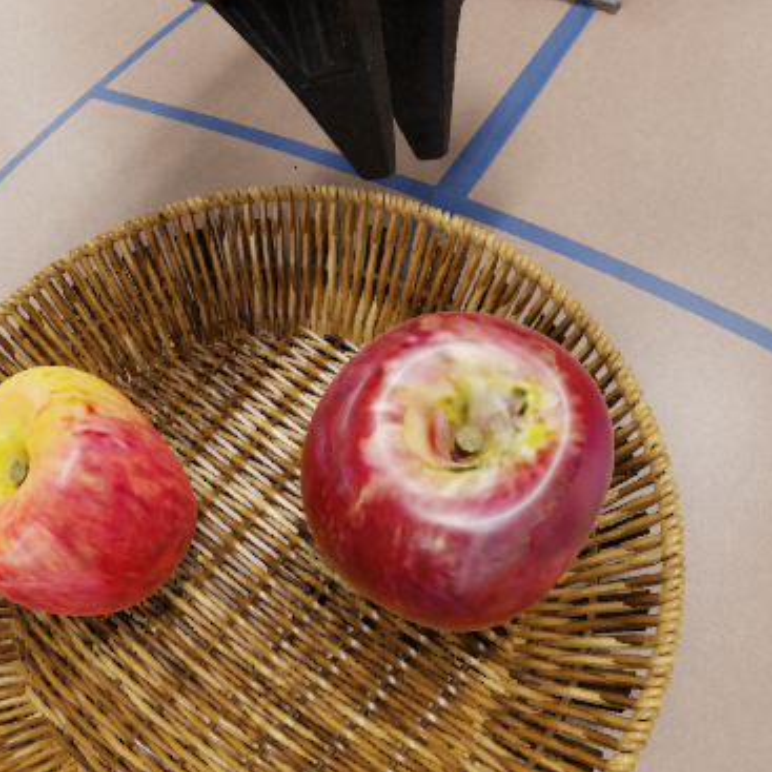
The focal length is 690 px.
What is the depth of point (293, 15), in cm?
18.2
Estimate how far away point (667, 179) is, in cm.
26.8
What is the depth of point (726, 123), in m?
0.279
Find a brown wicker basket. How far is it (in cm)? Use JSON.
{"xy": [274, 701], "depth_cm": 19.1}
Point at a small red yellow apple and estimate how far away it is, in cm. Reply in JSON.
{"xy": [57, 436], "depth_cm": 16.5}
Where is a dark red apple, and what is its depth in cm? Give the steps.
Location: (510, 444)
Edges: (384, 607), (525, 326)
Size in pixels = √((525 − 384)² + (607 − 326)²) = 314 px
Actual size ≈ 7.1 cm
Distance from the camera = focal length × actual size ÷ size in pixels = 690 × 7.1 ÷ 314 = 15.6 cm
